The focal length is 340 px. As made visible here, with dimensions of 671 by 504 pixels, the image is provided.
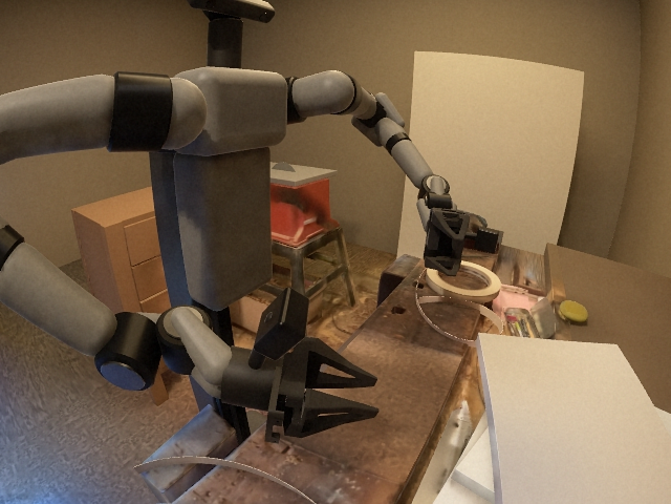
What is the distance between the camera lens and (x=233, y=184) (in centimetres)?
53.6

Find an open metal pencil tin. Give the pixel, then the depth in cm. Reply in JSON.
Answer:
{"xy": [542, 318], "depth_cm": 76.7}

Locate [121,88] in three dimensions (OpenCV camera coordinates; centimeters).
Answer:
(-20.5, -15.6, 25.8)

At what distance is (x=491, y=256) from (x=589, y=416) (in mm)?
845

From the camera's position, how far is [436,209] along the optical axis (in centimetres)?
58.4

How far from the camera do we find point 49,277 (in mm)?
226

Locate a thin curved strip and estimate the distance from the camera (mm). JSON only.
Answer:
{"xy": [163, 463], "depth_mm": 361}

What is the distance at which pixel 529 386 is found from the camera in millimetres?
341

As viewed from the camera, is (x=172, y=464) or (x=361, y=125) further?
(x=361, y=125)

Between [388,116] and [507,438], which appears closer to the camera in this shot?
[507,438]

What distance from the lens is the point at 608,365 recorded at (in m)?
0.36

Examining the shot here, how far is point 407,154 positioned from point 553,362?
0.55 metres

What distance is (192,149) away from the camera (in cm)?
45.6

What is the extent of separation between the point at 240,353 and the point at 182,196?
330 millimetres

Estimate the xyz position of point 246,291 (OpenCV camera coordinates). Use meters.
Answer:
(-0.168, 0.074, 0.632)

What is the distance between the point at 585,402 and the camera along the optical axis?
30.5cm

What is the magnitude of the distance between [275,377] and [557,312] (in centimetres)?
79.5

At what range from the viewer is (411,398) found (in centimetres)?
51.9

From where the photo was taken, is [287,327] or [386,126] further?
[386,126]

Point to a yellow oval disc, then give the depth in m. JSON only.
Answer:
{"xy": [572, 313], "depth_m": 0.711}
